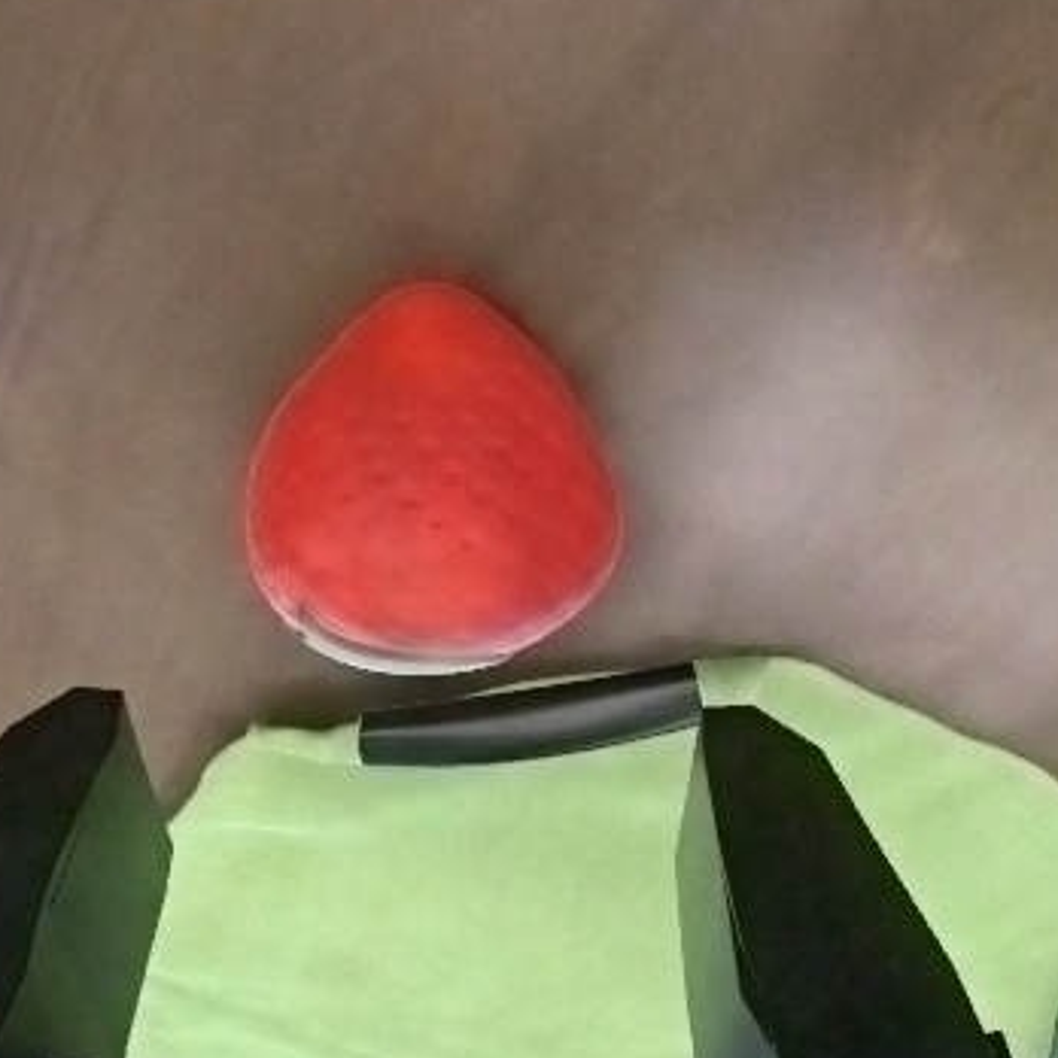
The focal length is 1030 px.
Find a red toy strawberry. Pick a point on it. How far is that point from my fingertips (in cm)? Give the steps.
Where the fingertips would meet: pixel (418, 797), depth ≈ 9.7 cm
Red toy strawberry: pixel (372, 521), depth ≈ 10.5 cm
Forward = object depth − fingertip depth = 10.5 − 9.7 = 0.8 cm
Right of the fingertips ≈ -0.5 cm
Down from the fingertips ≈ -2.7 cm
Total distance = √(forward² + right² + down²) = √(0.8² + (-0.5)² + (-2.7)²) = 2.9 cm
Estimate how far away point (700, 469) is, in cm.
14.0
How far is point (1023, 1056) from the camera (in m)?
0.21
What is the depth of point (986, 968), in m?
0.19
